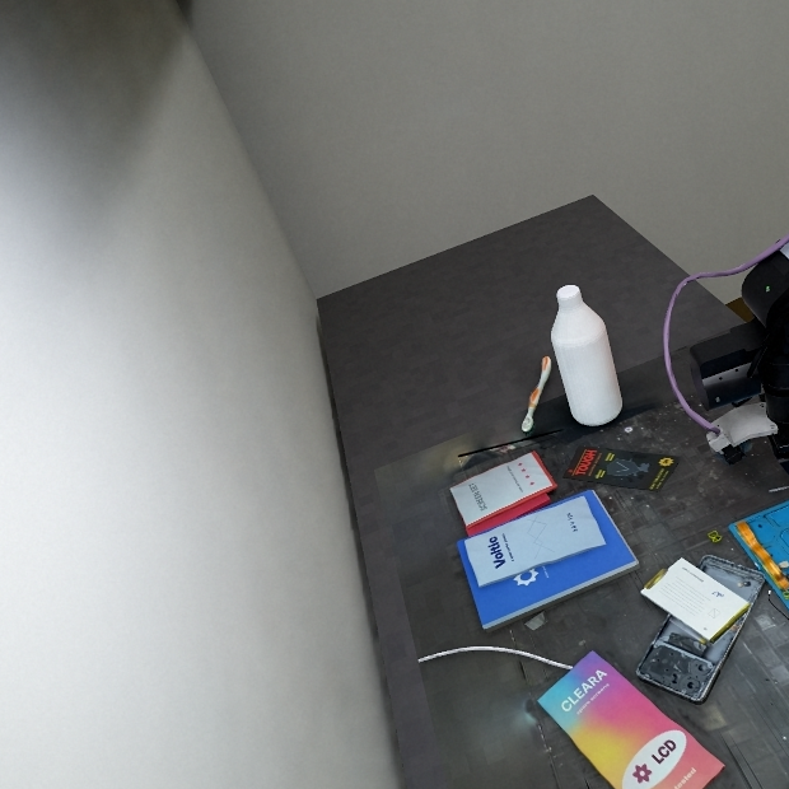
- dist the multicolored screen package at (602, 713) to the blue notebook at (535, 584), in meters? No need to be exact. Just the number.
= 0.19
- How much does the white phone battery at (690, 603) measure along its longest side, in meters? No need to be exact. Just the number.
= 0.10
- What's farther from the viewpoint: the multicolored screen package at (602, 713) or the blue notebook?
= blue notebook
